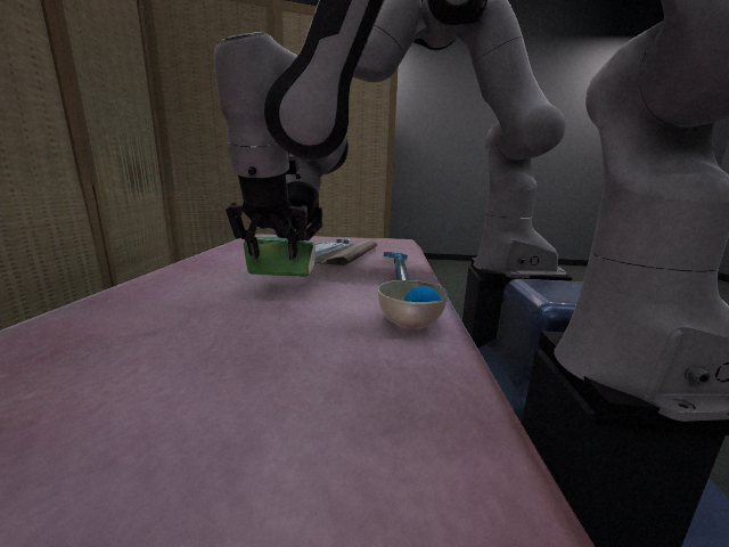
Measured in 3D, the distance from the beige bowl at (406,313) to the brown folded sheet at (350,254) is 479 mm.
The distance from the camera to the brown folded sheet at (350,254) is 950 mm.
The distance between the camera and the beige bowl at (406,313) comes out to 498 mm.
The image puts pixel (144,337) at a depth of 480 mm.
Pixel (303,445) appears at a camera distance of 295 mm.
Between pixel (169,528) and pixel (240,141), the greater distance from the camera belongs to pixel (240,141).
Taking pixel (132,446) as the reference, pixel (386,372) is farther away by 125 mm.
